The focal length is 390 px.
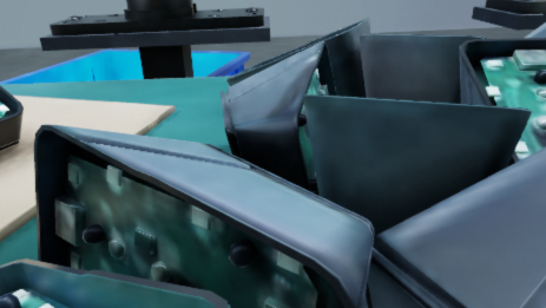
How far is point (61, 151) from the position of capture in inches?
3.17

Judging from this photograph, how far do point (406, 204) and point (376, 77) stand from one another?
3.03 inches

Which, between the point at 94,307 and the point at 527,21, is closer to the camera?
the point at 94,307

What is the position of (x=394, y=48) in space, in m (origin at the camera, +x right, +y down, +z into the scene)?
(0.043, -0.038, 0.143)

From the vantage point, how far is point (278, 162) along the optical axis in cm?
9.5

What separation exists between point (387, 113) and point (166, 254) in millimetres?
49

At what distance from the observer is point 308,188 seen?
0.095 meters

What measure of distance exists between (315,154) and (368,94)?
0.243ft

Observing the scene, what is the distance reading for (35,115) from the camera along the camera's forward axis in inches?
7.65

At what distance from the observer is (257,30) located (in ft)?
1.119

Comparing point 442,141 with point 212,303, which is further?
point 442,141

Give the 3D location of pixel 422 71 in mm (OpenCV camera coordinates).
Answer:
(52, -29, 141)

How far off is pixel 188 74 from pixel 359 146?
1.099ft

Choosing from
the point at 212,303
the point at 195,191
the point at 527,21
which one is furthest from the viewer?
the point at 527,21

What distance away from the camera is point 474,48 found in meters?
0.129

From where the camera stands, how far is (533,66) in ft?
0.402

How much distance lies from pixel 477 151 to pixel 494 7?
0.382 metres

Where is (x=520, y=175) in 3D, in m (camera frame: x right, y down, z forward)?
(0.039, 0.003, 0.066)

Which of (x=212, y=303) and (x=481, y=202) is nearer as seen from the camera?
(x=212, y=303)

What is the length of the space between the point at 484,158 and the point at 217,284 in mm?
53

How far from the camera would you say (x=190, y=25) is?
34.3cm

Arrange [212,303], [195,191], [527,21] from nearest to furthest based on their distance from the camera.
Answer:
[212,303]
[195,191]
[527,21]

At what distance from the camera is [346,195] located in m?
0.086
